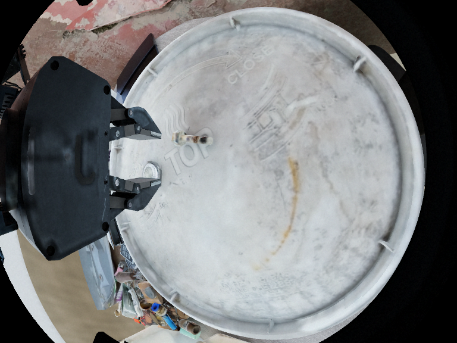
Could you estimate how far the big hex bolt is from the fingertips of the gripper (cm)? Leave out the unit.
5.0
Homework: in the wrist camera image, how far above or below the gripper axis is the point at (x=182, y=192) (cm)?
4.1 down
from the fingertips, is the point at (x=140, y=280) under 50 cm away
yes
Relative to the gripper, where exactly is the point at (x=238, y=195): left/right, above/below, ahead/behind (cm)?
9.0 right, 3.7 down, 1.5 forward
Say whether the arm needs to shift left or right to align with the point at (x=182, y=192).
right
How far ahead along the tool axis is the point at (x=182, y=192) from the TCP (cm)? Leave out the unit.
4.6
